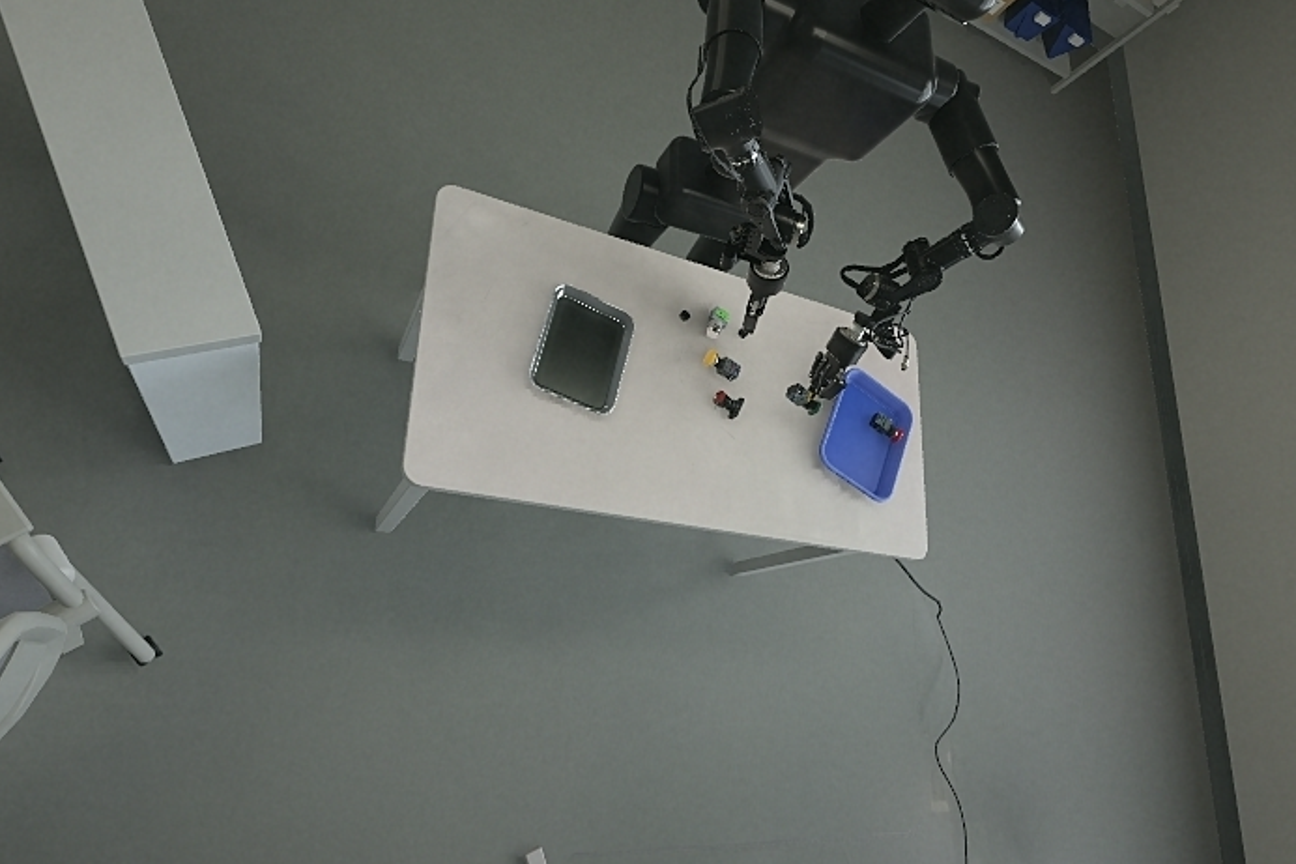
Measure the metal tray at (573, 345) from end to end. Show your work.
Actual span ≈ 17.7 cm
Endpoints: (540, 335), (626, 362)
Span in the image = √((626 - 540)² + (362 - 335)²) = 90 px
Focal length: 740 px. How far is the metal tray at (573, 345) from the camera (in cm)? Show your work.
Depth = focal length · actual span / span in the image = 740 · 17.7 / 90 = 145.5 cm
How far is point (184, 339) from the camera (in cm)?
119.0
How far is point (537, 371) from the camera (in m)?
1.414
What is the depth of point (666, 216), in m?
1.644
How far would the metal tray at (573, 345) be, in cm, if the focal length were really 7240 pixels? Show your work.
Depth = focal length · actual span / span in the image = 7240 · 17.7 / 90 = 1423.9 cm
